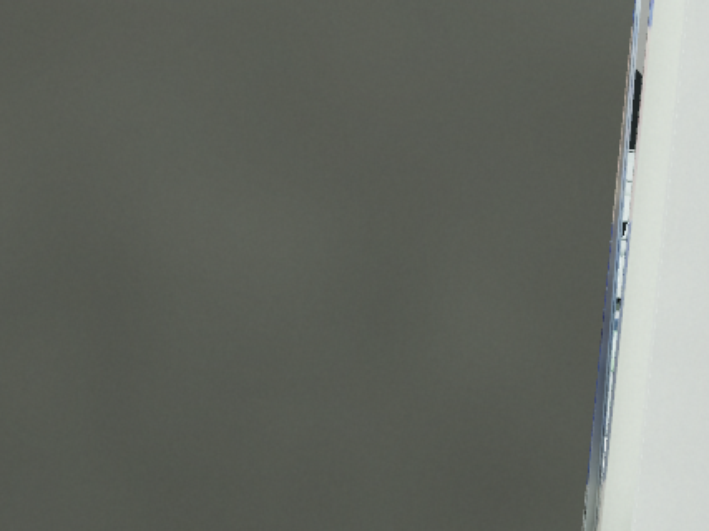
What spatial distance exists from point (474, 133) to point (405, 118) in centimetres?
8.4

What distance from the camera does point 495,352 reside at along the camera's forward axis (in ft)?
10.929

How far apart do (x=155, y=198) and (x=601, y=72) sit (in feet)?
1.893

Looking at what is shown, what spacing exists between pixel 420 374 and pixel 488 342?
0.094 m

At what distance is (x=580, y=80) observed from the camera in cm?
324.7

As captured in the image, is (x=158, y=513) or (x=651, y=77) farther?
(x=158, y=513)

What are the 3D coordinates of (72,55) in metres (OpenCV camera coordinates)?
(-0.344, -0.256, 3.425)

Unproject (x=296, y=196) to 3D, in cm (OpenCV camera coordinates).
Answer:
(-7.0, -8.3, 337.1)

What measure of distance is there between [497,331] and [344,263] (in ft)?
0.664

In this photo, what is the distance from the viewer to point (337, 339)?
338.6cm

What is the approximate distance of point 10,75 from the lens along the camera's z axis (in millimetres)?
3452

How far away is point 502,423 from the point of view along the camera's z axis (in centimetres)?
334.3

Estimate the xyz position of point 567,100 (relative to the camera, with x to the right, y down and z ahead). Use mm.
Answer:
(246, -191, 3256)

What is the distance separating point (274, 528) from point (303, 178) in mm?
437

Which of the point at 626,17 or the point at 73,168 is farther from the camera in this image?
the point at 73,168

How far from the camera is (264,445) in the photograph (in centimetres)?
343.6

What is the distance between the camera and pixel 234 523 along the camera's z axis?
11.366 ft

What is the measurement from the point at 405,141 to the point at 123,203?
14.53 inches

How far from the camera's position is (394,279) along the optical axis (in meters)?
3.353

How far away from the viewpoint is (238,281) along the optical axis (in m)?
3.410
